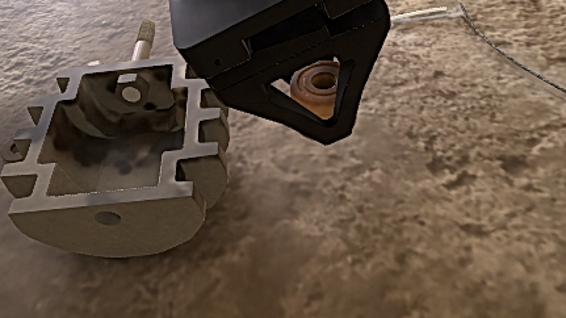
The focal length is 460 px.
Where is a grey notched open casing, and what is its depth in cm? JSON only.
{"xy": [172, 143], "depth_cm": 25.5}
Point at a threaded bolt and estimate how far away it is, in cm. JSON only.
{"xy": [142, 42], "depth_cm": 27.5}
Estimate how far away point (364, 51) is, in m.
0.166
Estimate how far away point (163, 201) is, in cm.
19.5
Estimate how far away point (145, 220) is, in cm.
20.6
